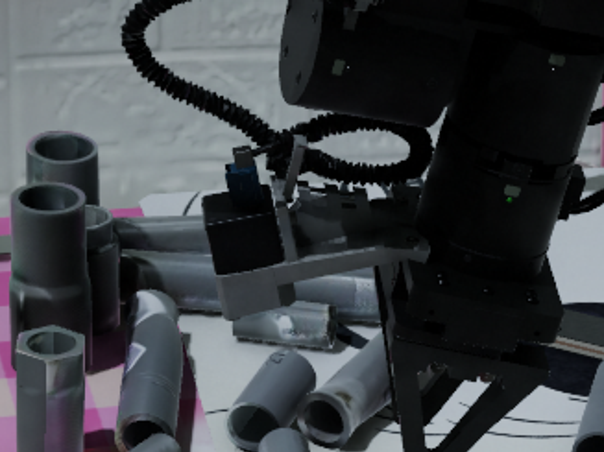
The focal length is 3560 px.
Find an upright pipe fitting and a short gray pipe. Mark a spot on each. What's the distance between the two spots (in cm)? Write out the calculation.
Upright pipe fitting: at (61, 401), depth: about 161.4 cm
Short gray pipe: at (599, 428), depth: about 165.6 cm
Difference across the image: about 24.4 cm
Depth difference = 165.6 - 161.4 = 4.2 cm
Distance = sqrt(difference across the image^2 + depth difference^2) = sqrt(24.4^2 + 4.2^2) = 24.8 cm
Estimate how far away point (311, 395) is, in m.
1.663
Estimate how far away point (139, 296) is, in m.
1.737
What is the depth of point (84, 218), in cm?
168.2
